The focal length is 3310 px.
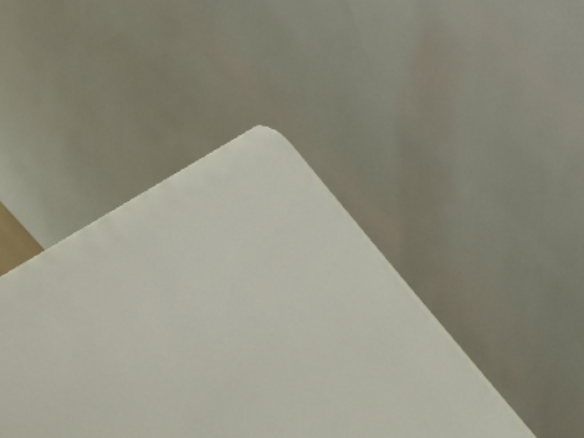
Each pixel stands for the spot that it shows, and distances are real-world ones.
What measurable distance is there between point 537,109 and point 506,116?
0.011m

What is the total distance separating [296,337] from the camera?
1.441 feet

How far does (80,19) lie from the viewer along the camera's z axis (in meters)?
0.666

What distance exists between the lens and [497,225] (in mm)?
563

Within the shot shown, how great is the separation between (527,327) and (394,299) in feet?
0.454

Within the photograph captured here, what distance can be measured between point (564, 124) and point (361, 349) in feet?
0.314

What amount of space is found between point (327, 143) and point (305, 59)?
0.020m

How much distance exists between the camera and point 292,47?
59.0 centimetres

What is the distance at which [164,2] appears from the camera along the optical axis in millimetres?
625

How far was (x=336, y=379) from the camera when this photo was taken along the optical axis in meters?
0.436

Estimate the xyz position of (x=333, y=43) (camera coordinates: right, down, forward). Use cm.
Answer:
(0.7, -3.0, 57.4)

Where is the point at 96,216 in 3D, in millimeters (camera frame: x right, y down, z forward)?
(-43, 0, 728)

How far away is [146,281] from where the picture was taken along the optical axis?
0.444 m

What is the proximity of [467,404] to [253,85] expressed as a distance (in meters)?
0.189

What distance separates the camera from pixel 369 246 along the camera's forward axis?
446 millimetres

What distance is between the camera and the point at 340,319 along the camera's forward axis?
440mm

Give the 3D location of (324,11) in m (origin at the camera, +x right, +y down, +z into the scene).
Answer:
(0.006, -0.036, 0.570)
